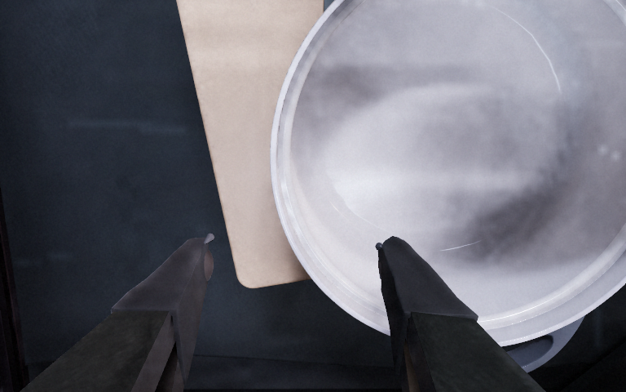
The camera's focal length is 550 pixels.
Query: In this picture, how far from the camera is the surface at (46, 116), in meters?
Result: about 0.308 meters
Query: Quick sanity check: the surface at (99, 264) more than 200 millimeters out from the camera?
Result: yes
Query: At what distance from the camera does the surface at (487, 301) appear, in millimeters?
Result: about 179 millimeters
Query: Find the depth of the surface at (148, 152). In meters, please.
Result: about 0.315 meters
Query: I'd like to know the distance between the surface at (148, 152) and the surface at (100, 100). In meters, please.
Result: about 0.038 meters
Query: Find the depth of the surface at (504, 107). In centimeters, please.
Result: about 19.9 centimeters
